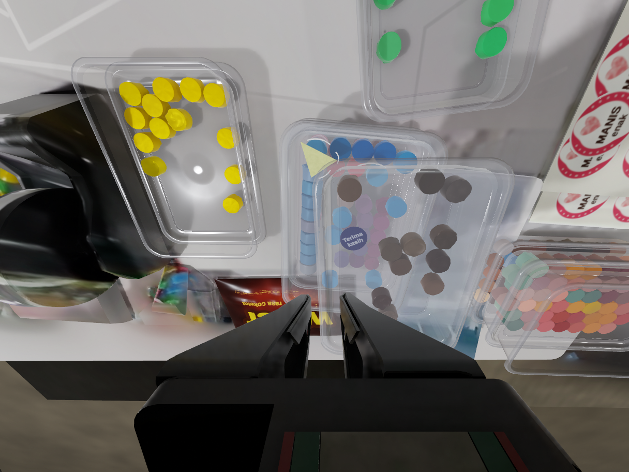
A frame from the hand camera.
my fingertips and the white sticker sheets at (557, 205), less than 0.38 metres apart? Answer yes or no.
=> Yes.
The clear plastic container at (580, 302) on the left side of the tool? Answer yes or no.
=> No.
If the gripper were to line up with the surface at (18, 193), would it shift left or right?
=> Left.
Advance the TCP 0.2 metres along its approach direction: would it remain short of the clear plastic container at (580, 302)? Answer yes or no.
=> No.
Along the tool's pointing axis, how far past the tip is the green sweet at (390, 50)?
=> 102 millimetres.
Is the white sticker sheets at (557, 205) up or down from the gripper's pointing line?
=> Up.
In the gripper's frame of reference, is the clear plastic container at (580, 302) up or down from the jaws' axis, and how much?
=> Down by 56 millimetres.
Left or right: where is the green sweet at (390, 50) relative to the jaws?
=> Right.
